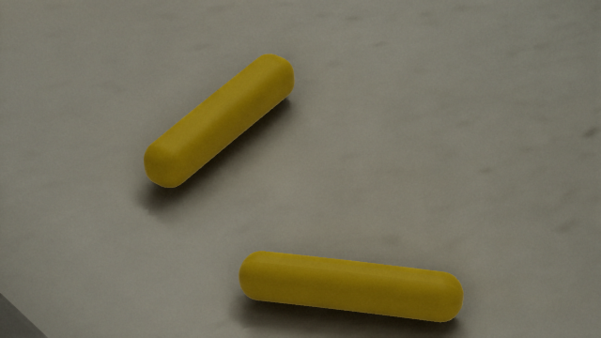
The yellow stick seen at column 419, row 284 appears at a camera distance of 55.2 centimetres.
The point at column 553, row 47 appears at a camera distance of 63.4 centimetres.
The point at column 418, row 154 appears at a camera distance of 60.6 centimetres.
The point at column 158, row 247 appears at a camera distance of 58.6 centimetres.
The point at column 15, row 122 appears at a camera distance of 62.5 centimetres.
